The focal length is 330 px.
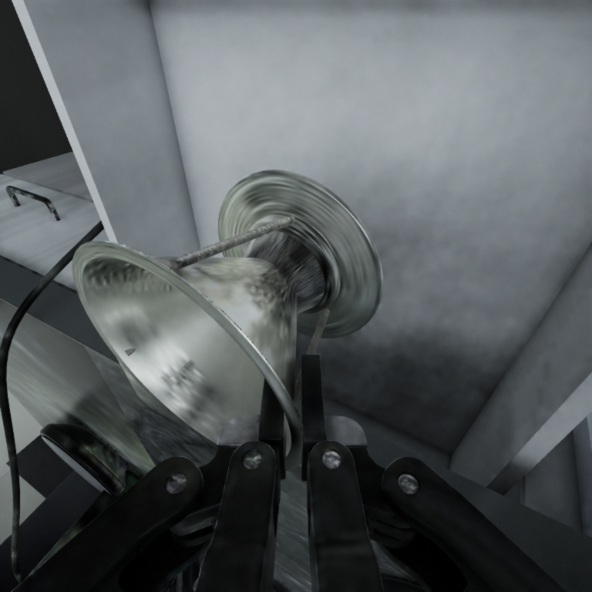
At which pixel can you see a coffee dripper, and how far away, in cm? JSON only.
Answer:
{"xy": [211, 343], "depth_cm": 17.0}

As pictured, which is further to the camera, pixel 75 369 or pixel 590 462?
pixel 75 369

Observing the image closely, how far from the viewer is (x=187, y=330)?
0.167 metres

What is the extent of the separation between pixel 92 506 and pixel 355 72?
62.9 cm

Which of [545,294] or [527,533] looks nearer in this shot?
[527,533]

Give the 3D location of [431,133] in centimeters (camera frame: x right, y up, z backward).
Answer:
(8.8, 10.6, -21.8)

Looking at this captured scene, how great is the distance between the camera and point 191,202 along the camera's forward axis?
1.194 ft

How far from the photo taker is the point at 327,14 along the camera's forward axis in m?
0.209

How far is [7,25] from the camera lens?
51.54 inches

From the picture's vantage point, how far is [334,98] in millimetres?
234

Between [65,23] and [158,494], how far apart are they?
288mm

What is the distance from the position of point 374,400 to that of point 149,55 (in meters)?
0.411

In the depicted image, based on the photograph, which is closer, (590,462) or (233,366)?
(233,366)

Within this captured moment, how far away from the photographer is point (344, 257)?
154 mm

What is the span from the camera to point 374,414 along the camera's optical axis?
42.3 centimetres

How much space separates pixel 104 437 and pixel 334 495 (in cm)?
52.4

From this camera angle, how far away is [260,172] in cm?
15.2

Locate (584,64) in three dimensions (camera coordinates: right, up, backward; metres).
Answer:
(0.146, 0.117, -0.169)
